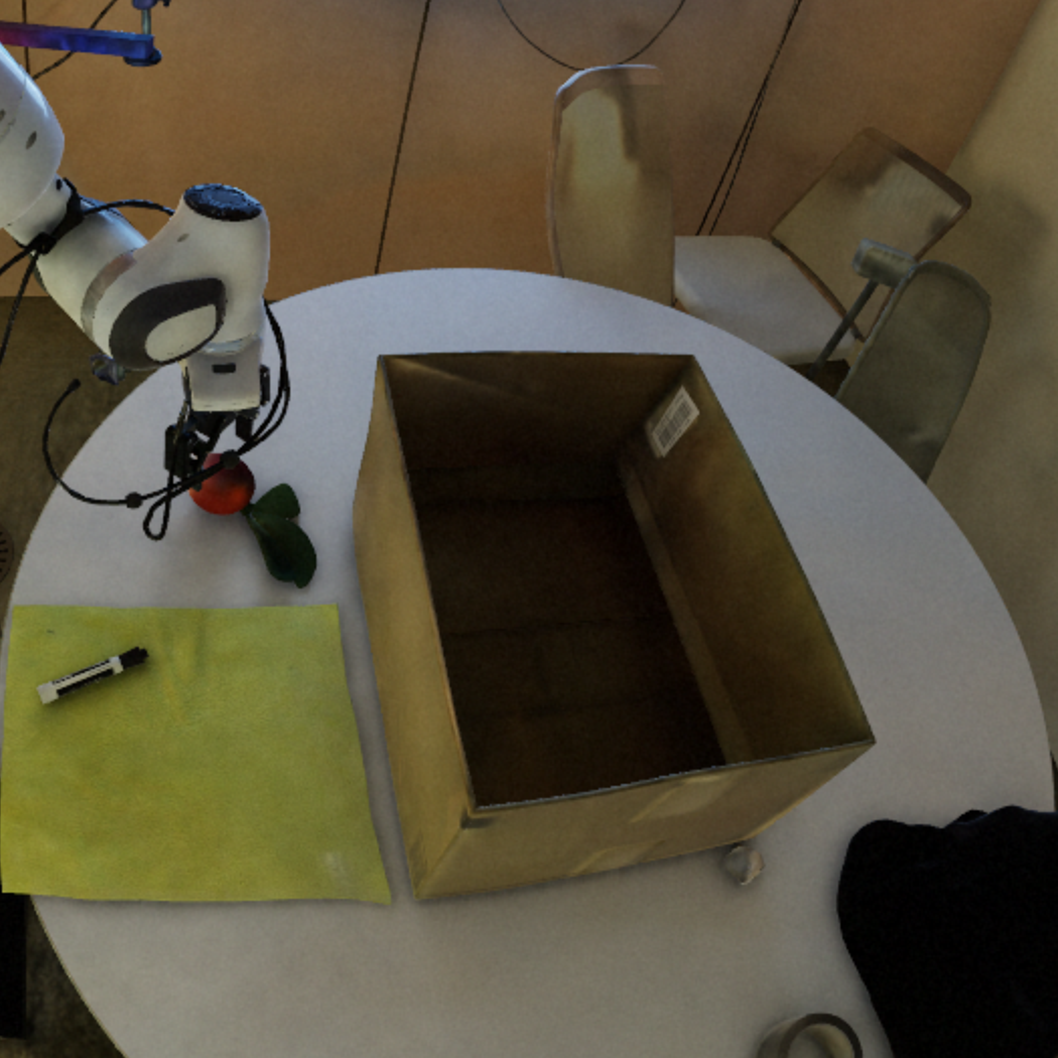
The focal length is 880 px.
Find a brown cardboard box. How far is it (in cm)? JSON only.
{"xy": [575, 704], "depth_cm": 93.2}
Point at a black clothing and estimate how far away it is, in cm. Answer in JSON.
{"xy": [1004, 962], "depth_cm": 72.3}
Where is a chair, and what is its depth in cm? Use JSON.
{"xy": [899, 355], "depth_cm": 149.0}
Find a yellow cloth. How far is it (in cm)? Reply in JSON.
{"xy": [269, 813], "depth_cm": 79.0}
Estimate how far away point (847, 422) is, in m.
1.359
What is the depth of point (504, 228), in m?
2.251
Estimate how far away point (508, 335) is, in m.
1.301
